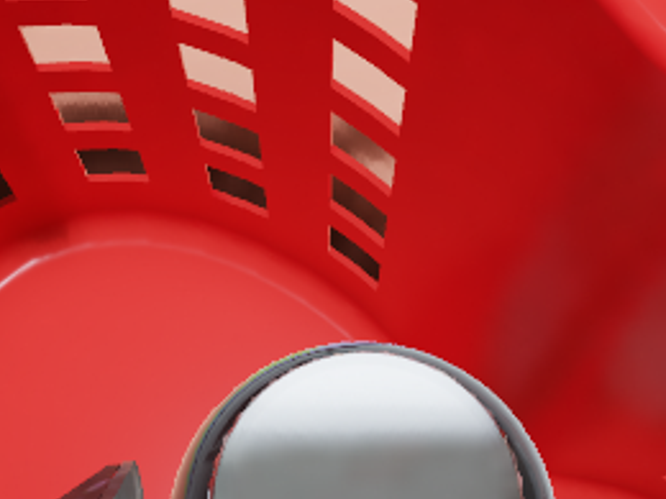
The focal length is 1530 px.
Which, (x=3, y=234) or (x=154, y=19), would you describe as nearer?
(x=154, y=19)

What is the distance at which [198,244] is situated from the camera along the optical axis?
0.24m

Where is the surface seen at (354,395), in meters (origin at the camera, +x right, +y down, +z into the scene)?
(0.002, 0.013, 0.133)

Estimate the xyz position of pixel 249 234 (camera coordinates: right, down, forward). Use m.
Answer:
(-0.013, -0.002, 0.235)

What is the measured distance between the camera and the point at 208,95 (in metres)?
0.19

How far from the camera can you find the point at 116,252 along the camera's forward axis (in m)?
0.24

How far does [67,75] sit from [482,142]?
65mm

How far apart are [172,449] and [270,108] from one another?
66 millimetres

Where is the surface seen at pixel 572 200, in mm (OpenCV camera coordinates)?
(22, -5, 143)

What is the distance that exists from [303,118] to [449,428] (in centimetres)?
6.4

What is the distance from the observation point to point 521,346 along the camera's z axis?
0.18 metres

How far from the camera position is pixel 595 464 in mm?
218

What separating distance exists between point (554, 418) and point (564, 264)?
49mm

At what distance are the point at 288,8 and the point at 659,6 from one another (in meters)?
0.06

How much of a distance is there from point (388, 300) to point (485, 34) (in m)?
0.09

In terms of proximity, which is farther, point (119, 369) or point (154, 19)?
point (119, 369)

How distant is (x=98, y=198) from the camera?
233mm

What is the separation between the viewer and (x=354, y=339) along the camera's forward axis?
0.23 metres

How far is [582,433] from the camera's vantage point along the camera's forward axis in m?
0.20

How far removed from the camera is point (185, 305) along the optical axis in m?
0.24
